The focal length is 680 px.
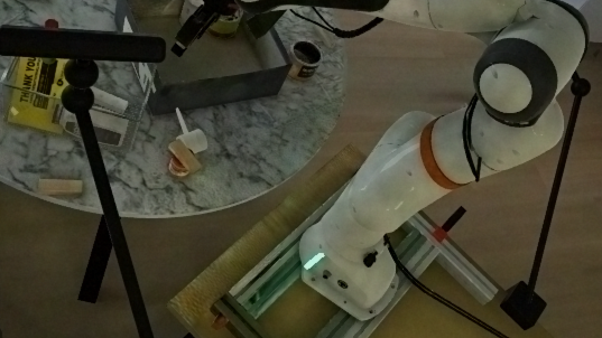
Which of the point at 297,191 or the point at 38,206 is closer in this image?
the point at 297,191

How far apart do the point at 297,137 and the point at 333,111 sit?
13.3cm

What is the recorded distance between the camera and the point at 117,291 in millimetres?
2003

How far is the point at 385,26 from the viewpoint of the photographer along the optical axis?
9.881ft

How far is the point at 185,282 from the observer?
2086mm

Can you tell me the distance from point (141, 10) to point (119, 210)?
0.505 m

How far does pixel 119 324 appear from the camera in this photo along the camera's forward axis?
1.957m

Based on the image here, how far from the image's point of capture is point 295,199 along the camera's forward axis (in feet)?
4.925

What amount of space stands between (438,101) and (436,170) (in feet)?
6.306

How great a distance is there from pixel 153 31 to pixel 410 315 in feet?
2.813

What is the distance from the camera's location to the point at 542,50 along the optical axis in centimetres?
81.5

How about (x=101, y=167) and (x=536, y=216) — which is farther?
(x=536, y=216)

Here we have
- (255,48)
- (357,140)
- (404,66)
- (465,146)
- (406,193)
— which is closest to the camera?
(465,146)

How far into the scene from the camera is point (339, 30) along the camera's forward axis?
1.176m

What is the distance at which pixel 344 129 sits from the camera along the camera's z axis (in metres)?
2.618

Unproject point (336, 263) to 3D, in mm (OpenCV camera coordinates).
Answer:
(69, 181, 1308)

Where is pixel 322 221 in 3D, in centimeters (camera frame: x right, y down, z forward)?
(4.2, 10.1, 132.0)
